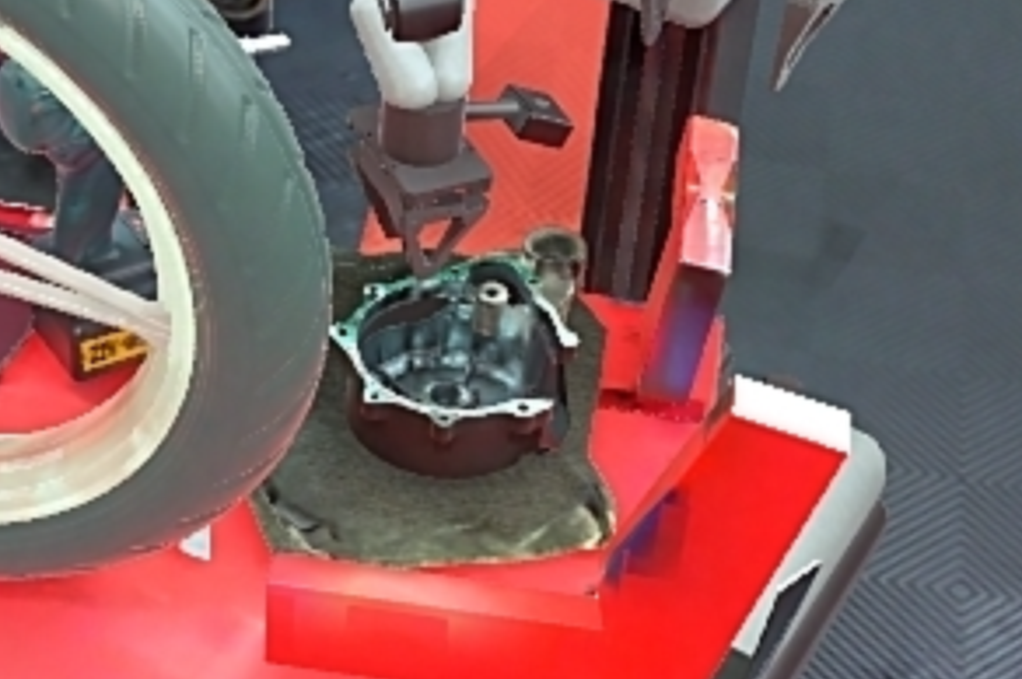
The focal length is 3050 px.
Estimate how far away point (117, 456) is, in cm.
184.8
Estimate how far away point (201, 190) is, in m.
1.68
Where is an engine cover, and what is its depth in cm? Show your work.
Location: (467, 369)
Opposite edges: (343, 408), (567, 332)
Apparent size = sqrt((567 - 343)**2 + (408 - 332)**2) = 237 px
Real size ~ 16.4 cm
Depth = focal length * real size / apparent size = 3050 * 16.4 / 237 = 211.1 cm
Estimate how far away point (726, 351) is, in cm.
285.0
